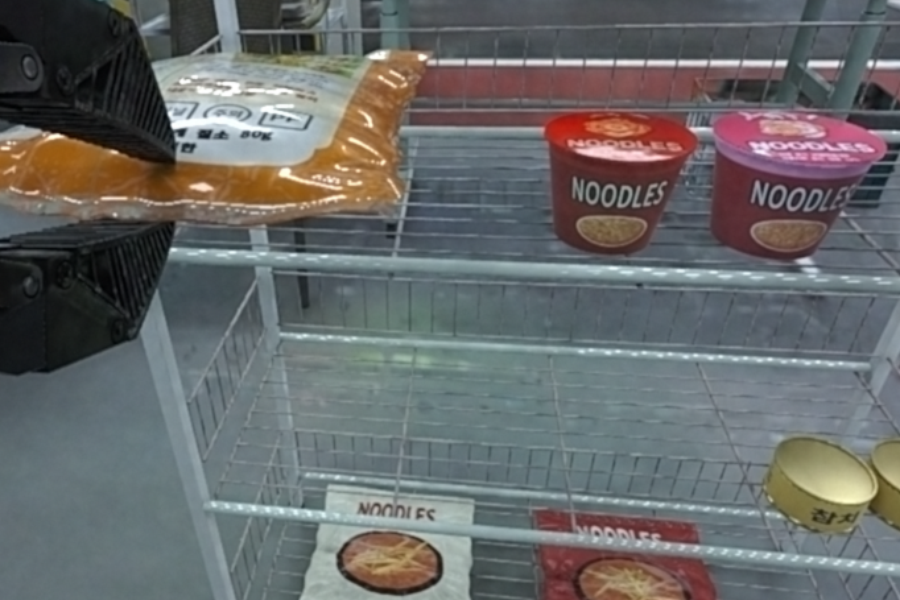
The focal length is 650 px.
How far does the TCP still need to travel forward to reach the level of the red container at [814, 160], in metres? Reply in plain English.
The red container at [814, 160] lies ahead of the gripper tips, along the gripper axis, by 0.213 metres.
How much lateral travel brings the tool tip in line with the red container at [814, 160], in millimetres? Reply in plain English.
To line the gripper up with the red container at [814, 160], it needs to move 295 millimetres right.
